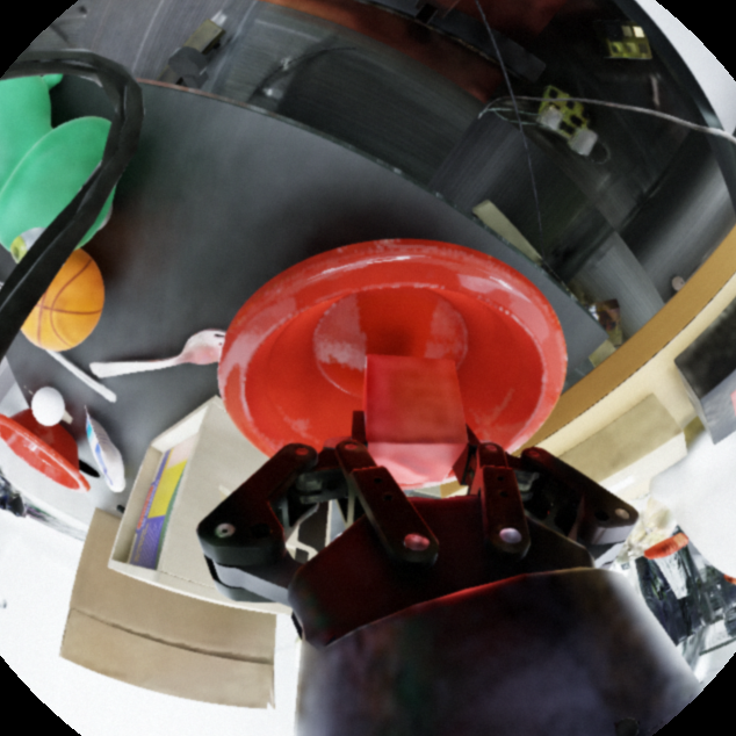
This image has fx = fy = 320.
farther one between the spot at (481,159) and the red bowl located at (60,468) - the spot at (481,159)
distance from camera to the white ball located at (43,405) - 19.8 cm
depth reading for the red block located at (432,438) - 13.4 cm
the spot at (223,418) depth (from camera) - 21.9 cm
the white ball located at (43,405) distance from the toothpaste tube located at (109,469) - 11.7 cm
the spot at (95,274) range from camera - 12.7 cm
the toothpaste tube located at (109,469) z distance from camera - 27.9 cm
